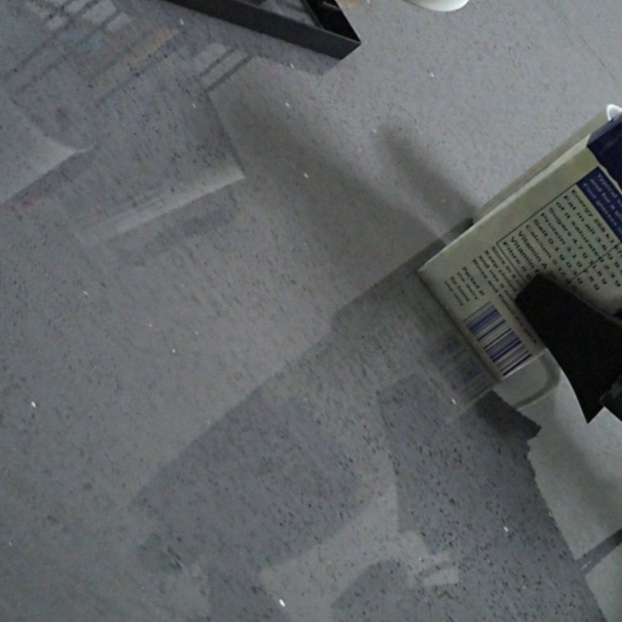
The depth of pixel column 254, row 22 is 1.5m.
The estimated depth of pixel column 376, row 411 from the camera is 1.3m.
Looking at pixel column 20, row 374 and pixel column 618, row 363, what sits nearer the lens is pixel column 20, row 374.
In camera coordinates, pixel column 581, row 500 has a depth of 1.5m.
